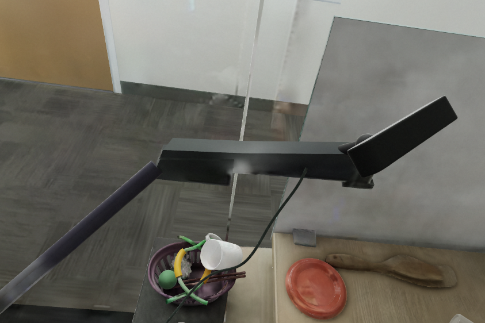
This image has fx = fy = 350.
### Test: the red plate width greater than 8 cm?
Yes

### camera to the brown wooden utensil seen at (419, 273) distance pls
About 85.2 cm from the camera.

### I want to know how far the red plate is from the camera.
I'd estimate 79.6 cm.

